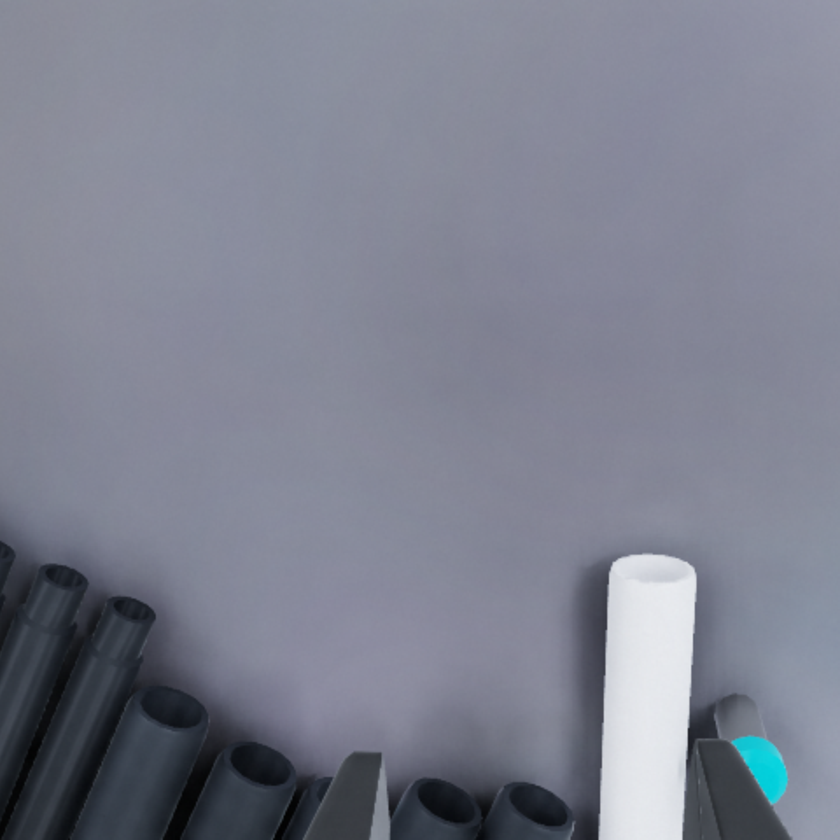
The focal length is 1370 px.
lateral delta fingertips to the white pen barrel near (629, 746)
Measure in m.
Right by 0.011 meters.
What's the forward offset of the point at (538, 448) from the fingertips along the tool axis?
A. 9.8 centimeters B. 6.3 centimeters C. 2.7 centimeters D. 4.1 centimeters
D
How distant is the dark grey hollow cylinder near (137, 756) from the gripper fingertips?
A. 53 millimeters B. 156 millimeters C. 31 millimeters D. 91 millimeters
A
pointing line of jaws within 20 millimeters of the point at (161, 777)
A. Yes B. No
B
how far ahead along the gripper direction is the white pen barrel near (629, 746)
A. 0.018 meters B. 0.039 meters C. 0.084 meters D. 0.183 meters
A
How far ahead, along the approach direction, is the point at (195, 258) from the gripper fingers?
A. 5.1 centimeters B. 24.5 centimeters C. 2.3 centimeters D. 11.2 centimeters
A
